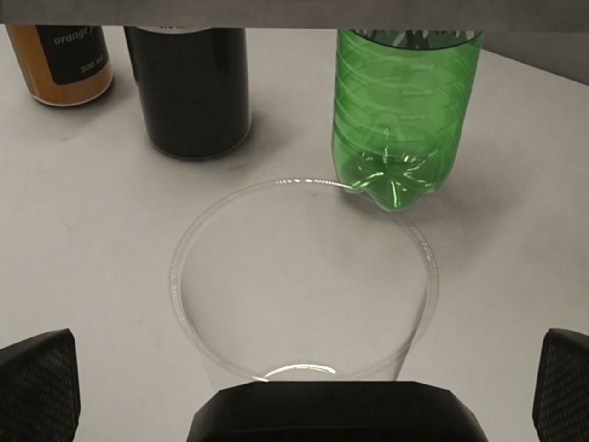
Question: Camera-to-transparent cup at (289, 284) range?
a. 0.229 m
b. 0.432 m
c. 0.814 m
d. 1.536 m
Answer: a. 0.229 m

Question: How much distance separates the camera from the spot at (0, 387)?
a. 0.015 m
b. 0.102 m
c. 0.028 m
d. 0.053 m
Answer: b. 0.102 m

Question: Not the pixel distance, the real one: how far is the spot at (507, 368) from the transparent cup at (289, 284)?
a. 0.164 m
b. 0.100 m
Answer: b. 0.100 m

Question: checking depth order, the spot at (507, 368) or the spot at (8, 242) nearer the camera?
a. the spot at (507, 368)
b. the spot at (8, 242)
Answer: a. the spot at (507, 368)

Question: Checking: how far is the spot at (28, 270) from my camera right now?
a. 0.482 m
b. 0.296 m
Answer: b. 0.296 m

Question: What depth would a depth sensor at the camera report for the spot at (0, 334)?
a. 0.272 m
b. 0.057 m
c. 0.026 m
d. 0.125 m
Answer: a. 0.272 m

